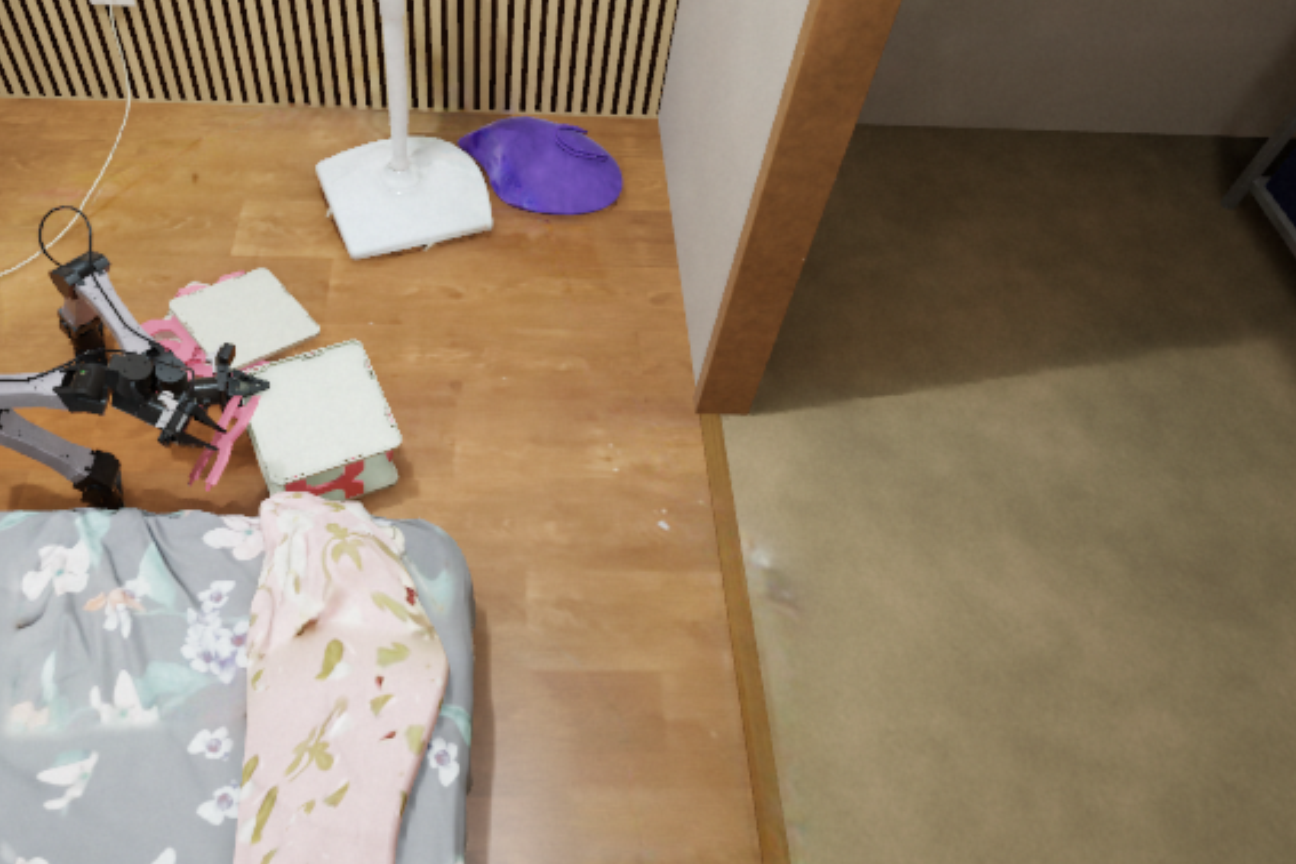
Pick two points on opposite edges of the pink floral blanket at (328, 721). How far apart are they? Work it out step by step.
Physical span ≈ 29.0 cm
Endpoints: (246, 716), (433, 729)
Span in the image = √((433 - 246)² + (729 - 716)²) = 187 px
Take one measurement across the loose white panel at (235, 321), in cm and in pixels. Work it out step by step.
Physical span ≈ 26.9 cm
Endpoints: (194, 339), (294, 297)
Span in the image = √((294 - 194)² + (339 - 297)²) = 108 px
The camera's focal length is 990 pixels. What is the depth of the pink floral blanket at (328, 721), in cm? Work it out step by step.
Distance = focal length · physical span / span in the image = 990 · 29.0 / 187 = 153.5 cm
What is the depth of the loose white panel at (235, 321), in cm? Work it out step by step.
Distance = focal length · physical span / span in the image = 990 · 26.9 / 108 = 246.6 cm
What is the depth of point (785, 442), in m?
2.258
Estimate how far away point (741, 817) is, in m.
1.754
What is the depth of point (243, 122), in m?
2.904
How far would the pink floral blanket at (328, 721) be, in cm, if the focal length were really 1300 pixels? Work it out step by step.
Distance = focal length · physical span / span in the image = 1300 · 29.0 / 187 = 201.6 cm
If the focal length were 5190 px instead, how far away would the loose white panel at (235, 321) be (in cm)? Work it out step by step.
Distance = focal length · physical span / span in the image = 5190 · 26.9 / 108 = 1292.7 cm
